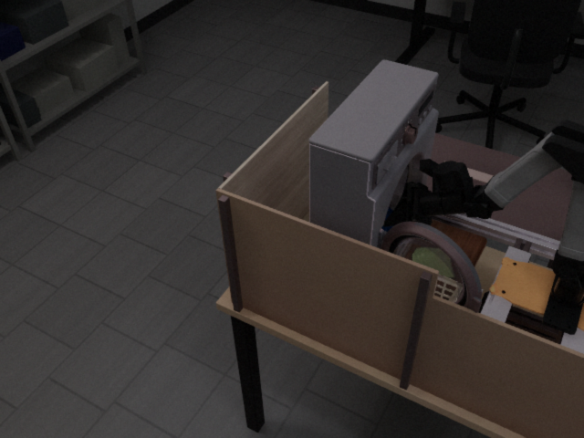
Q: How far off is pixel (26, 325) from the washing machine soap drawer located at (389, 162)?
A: 6.5 ft
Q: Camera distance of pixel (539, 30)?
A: 9.2 ft
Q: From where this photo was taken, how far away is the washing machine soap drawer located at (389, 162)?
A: 4.0 ft
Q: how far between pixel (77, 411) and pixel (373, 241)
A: 5.0 ft
